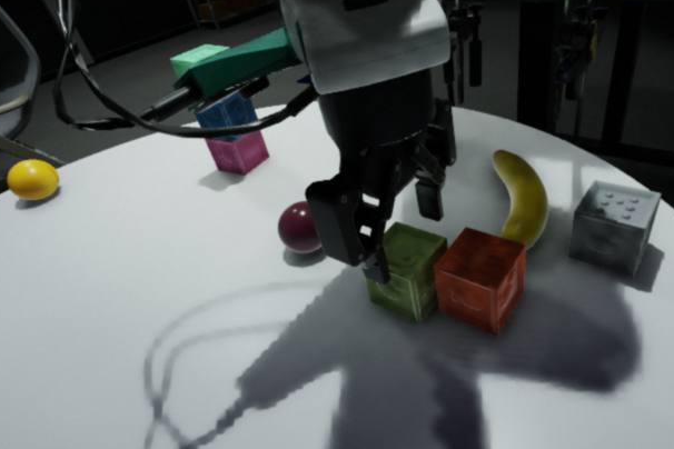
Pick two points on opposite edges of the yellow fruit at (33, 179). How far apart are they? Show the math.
Real size ~ 5.7 cm
Opposite edges: (33, 160), (33, 199)
Apparent size = 199 - 160 = 39 px
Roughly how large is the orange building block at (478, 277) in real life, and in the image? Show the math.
Real size ~ 7.5 cm
Opposite edges: (460, 320), (497, 236)
Apparent size = sqrt((497 - 460)**2 + (320 - 236)**2) = 92 px
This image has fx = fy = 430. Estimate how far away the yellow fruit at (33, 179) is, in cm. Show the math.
Depth = focal length * real size / apparent size = 430 * 5.7 / 39 = 62.8 cm
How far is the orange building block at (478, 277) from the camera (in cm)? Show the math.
Depth = focal length * real size / apparent size = 430 * 7.5 / 92 = 35.1 cm
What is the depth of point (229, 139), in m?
0.575
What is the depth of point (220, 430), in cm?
31.1
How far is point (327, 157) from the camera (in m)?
0.614
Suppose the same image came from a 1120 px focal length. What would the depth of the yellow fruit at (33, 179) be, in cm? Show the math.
Depth = focal length * real size / apparent size = 1120 * 5.7 / 39 = 163.7 cm
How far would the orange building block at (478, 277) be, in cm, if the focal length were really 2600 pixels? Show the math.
Depth = focal length * real size / apparent size = 2600 * 7.5 / 92 = 212.0 cm
